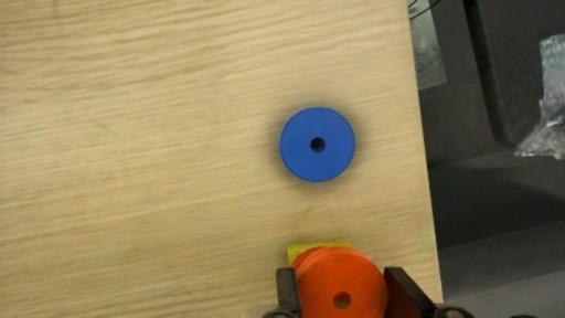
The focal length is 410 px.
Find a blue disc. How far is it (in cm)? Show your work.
Pixel: (300, 165)
Endpoints: (279, 144), (355, 144)
Span in pixels = 355 - 279 = 76 px
Actual span ≈ 3.7 cm
Distance = focal length * actual span / span in pixels = 410 * 3.7 / 76 = 20.0 cm
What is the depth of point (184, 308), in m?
0.217
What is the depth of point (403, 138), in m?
0.209
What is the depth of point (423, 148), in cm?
21.0
